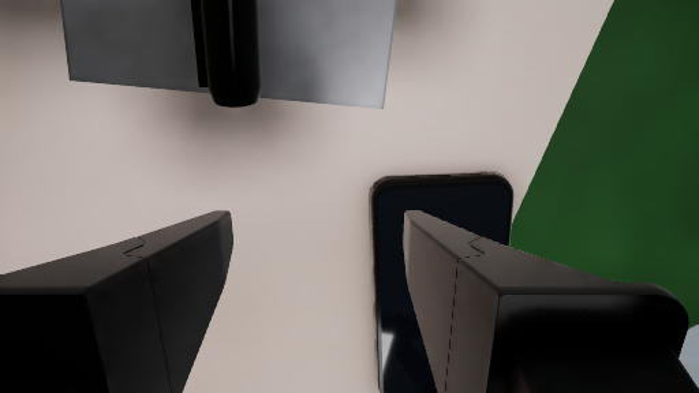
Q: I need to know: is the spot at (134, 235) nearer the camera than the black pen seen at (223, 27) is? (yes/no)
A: No.
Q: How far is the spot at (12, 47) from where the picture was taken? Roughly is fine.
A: 29 cm.
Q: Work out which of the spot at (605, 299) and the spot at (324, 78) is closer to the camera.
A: The spot at (605, 299).
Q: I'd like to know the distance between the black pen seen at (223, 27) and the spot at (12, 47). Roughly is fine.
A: 23 cm.
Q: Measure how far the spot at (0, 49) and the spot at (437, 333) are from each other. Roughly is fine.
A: 26 cm.
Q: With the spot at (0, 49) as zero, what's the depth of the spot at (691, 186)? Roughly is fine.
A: 39 cm.
